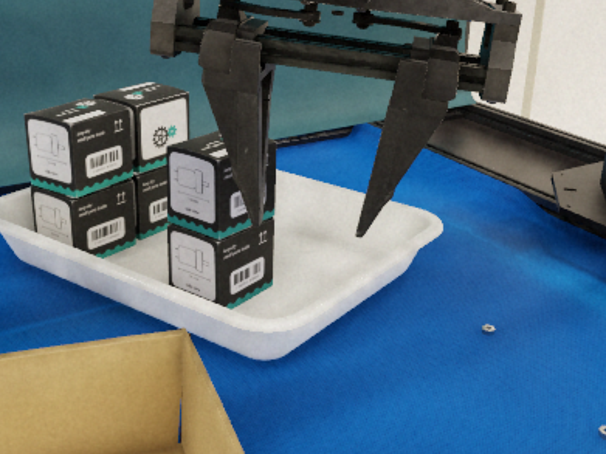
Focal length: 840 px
Q1. Camera-to-surface at <395, 45> range? I need it in centimetres. Format: JSON
A1. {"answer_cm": 37.7}

Q2. Ranking the white plastic tray located at <338, 276> and the surface at <377, 419> by distance from the camera, which comes out farther? Format: JSON
A2. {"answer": "white plastic tray located at <338, 276>"}

Q3. Compute the depth of the black box located at <78, 141> in camera coordinates. I need it in centimetres. Format: JSON
A3. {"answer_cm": 59.4}

Q4. Farther one, the surface at <351, 301> or the surface at <413, 183>? Format: JSON
A4. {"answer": "surface at <413, 183>"}

